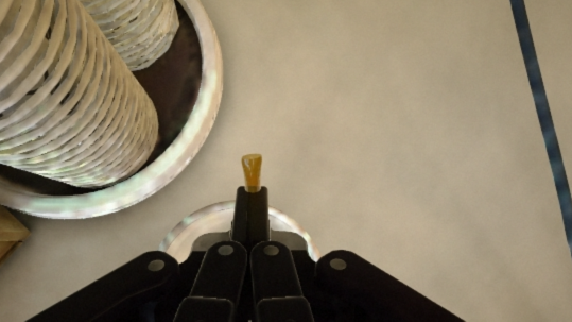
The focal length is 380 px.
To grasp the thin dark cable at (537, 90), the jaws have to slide right.
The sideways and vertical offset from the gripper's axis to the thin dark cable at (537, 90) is 15.5 centimetres right and 3.0 centimetres up.
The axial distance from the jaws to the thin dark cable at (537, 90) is 7.0 centimetres.
